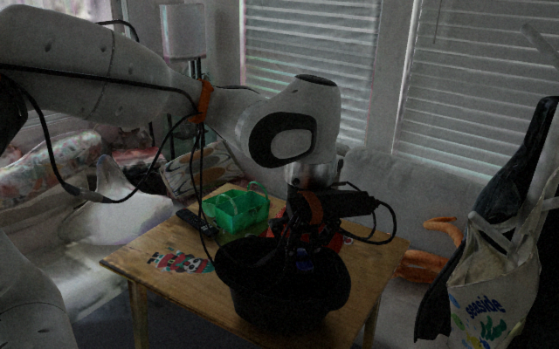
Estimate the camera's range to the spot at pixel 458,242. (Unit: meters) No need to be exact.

1.6

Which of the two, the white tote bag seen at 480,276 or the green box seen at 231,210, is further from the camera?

green box

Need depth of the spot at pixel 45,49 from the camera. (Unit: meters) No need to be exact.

0.4

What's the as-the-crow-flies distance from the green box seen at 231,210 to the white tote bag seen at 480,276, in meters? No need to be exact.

0.7

